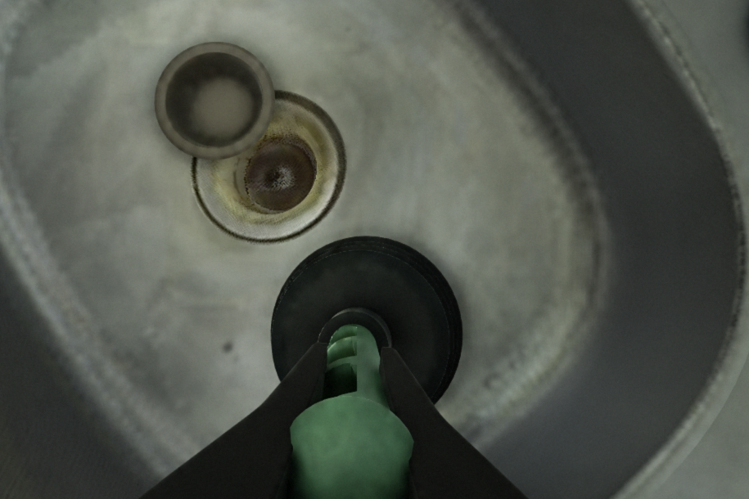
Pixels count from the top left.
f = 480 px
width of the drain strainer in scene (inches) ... 3
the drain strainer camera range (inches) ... 12
